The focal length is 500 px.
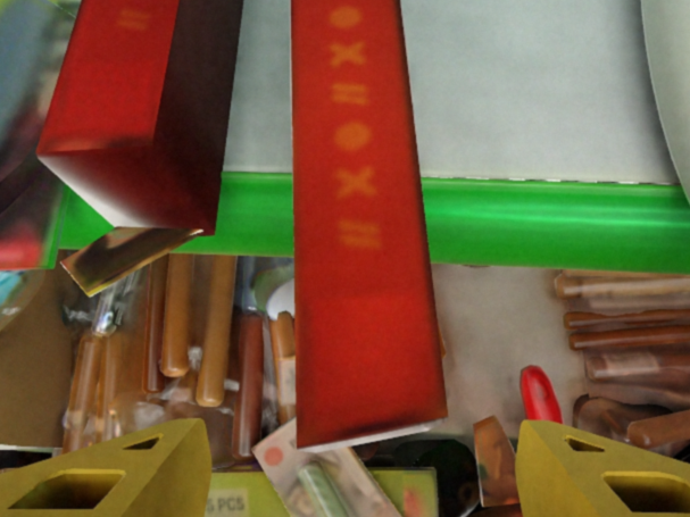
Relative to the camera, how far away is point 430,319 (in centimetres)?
10.1

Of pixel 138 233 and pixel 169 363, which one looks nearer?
pixel 138 233

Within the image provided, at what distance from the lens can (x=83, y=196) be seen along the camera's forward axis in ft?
0.446

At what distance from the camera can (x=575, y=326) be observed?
1.596ft

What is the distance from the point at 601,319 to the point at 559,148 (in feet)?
1.216

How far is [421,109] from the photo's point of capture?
7.06 inches

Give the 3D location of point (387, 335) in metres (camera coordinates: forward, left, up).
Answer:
(0.101, -0.008, -0.015)

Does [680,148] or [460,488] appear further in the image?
[460,488]

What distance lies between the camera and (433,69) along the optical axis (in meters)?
0.186

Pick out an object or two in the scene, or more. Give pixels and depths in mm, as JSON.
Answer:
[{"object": "long red box", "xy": [393, 360], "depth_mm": 99}]

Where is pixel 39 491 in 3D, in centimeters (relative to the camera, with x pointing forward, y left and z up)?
(6.8, 4.1, -3.1)

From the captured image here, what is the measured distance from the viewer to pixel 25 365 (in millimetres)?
424

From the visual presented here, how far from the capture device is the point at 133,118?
12.0 cm

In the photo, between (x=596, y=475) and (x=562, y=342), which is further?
(x=562, y=342)

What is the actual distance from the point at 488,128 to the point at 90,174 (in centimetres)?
12.6

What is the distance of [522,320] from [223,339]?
11.42 inches

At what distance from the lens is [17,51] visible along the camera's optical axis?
0.579 feet

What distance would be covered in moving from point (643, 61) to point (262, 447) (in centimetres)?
36.9
